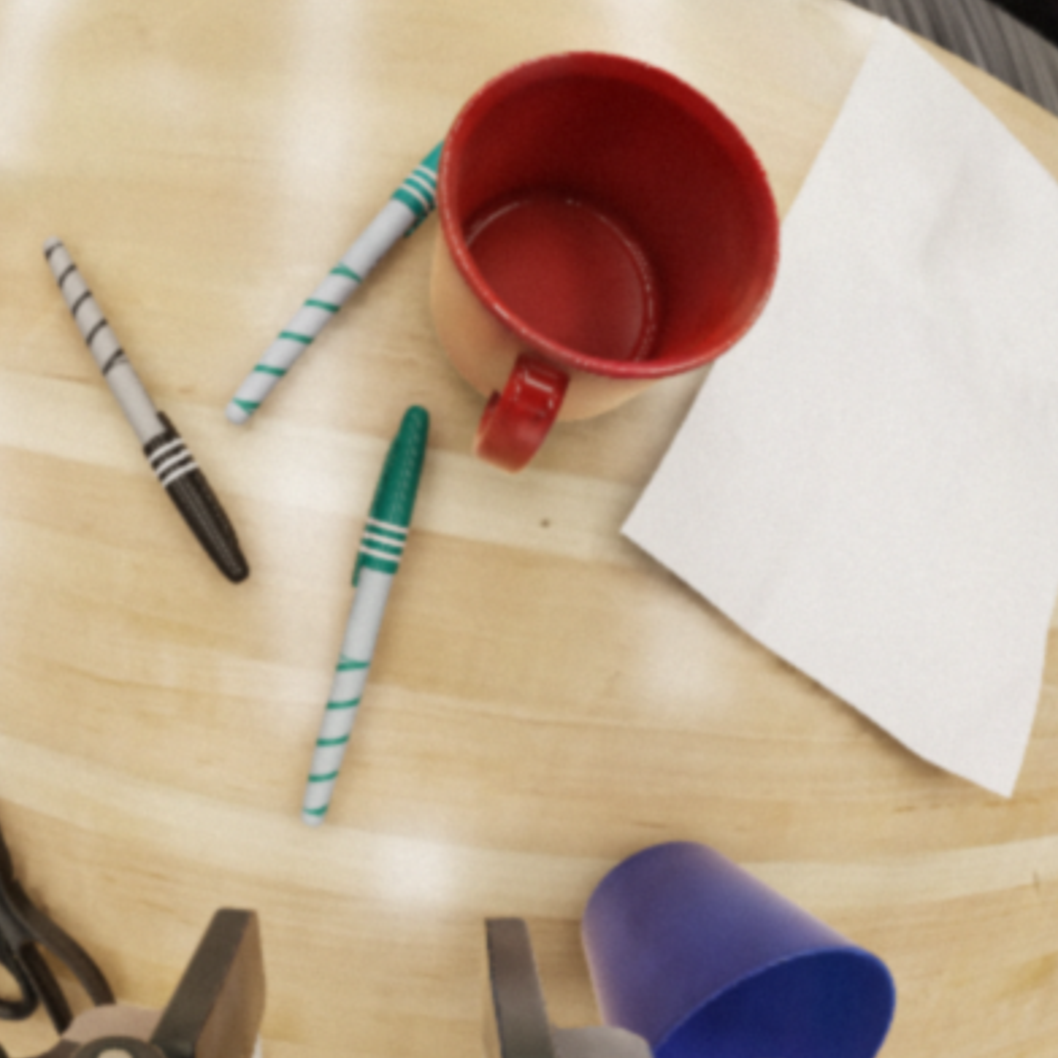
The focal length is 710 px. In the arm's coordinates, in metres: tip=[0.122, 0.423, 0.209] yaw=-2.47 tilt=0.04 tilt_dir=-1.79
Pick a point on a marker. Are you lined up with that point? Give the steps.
Marker: pixel (369, 580)
Spot straight below the gripper: (387, 747)
Error right in the image ≈ -0.005 m
Error up in the image ≈ 0.056 m
Image right, in the arm's axes = (cos(yaw), sin(yaw)) = (cos(-2.47), sin(-2.47)) = (-0.783, -0.622)
Image up, in the arm's axes = (-sin(yaw), cos(yaw)) = (0.622, -0.783)
Move = error right · image right + error up · image up = -0.005 · (-0.783, -0.622) + 0.056 · (0.622, -0.783) = (0.039, -0.041) m
Target = tip + move = (0.122, 0.423) + (0.039, -0.041) = (0.161, 0.382) m
Distance to move = √(0.039² + (-0.041)²) = 0.057 m
Lined up (within 0.02 m)? 0.057 ≥ 0.02, so no
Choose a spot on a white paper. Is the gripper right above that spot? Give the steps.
White paper: pixel (891, 564)
Spot straight below the gripper: (387, 747)
Error right in the image ≈ 0.185 m
Error up in the image ≈ 0.056 m
Image right, in the arm's axes = (cos(yaw), sin(yaw)) = (cos(-2.47), sin(-2.47)) = (-0.783, -0.622)
Image up, in the arm's axes = (-sin(yaw), cos(yaw)) = (0.622, -0.783)
Move = error right · image right + error up · image up = 0.185 · (-0.783, -0.622) + 0.056 · (0.622, -0.783) = (-0.110, -0.159) m
Target = tip + move = (0.122, 0.423) + (-0.110, -0.159) = (0.012, 0.264) m
Distance to move = √((-0.110)² + (-0.159)²) = 0.193 m
Lined up (within 0.02 m)? 0.193 ≥ 0.02, so no
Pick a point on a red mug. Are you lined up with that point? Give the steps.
Red mug: pixel (634, 231)
Spot straight below the gripper: (387, 747)
Error right in the image ≈ 0.083 m
Error up in the image ≈ 0.173 m
Image right, in the arm's axes = (cos(yaw), sin(yaw)) = (cos(-2.47), sin(-2.47)) = (-0.783, -0.622)
Image up, in the arm's axes = (-sin(yaw), cos(yaw)) = (0.622, -0.783)
Move = error right · image right + error up · image up = 0.083 · (-0.783, -0.622) + 0.173 · (0.622, -0.783) = (0.043, -0.187) m
Target = tip + move = (0.122, 0.423) + (0.043, -0.187) = (0.165, 0.236) m
Distance to move = √(0.043² + (-0.187)²) = 0.192 m
Lined up (within 0.02 m)? 0.192 ≥ 0.02, so no
